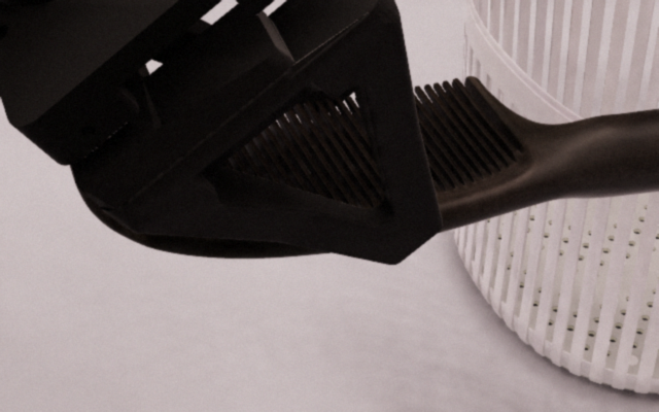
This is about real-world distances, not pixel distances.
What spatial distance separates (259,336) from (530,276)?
0.086 meters

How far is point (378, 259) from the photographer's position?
0.421 metres

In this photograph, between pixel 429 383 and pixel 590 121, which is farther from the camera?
pixel 429 383

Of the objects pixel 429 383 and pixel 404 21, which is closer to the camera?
pixel 429 383

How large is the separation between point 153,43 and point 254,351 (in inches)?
10.49

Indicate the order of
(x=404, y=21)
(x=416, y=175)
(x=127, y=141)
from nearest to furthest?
(x=127, y=141)
(x=416, y=175)
(x=404, y=21)

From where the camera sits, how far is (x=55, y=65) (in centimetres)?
35.5

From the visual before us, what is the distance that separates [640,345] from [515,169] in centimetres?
17.8

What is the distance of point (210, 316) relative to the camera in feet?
2.016

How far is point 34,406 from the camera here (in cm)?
58.2

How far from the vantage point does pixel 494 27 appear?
634 mm

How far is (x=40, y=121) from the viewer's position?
350mm

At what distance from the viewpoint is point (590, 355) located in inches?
23.71

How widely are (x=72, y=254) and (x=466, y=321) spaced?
129mm

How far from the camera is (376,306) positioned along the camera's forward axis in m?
0.621

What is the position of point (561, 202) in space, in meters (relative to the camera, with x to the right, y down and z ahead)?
(0.066, -0.001, 0.562)

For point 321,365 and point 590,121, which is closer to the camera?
point 590,121

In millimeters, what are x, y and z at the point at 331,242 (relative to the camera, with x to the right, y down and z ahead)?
(0, 8, 410)

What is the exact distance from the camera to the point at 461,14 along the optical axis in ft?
2.458

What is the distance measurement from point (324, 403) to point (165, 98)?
23.4cm

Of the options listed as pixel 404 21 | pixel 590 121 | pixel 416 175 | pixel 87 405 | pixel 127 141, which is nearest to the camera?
pixel 127 141

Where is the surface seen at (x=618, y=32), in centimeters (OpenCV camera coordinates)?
(9.7, -5.8, 65.9)

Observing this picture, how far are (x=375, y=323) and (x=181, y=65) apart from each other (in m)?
0.255
